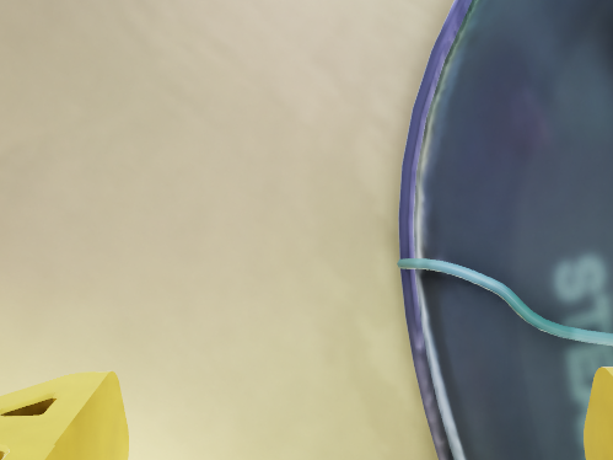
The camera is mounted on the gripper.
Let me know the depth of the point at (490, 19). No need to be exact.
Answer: about 20 centimetres
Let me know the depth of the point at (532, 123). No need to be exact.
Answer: about 19 centimetres
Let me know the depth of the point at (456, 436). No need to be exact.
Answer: about 22 centimetres
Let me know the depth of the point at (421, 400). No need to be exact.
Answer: about 23 centimetres
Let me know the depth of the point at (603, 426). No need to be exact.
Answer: about 9 centimetres
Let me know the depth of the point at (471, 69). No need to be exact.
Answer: about 20 centimetres
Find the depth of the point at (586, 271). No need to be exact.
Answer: about 19 centimetres
